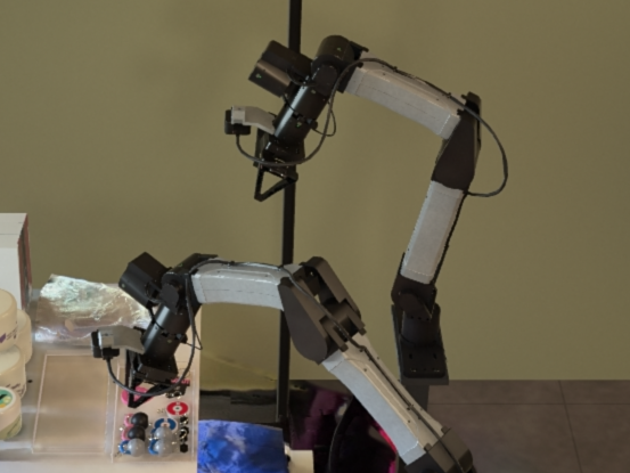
1. Where along the depth axis is the surface at (140, 351), counting from the camera? A rough figure will do.
approximately 2.7 m
2. Estimate how far from the lens the product boxes seen at (17, 228) is. A rough figure will do.
approximately 3.0 m
3. depth of the clear plastic tray seen at (72, 417)
A rough figure will do.
approximately 2.8 m
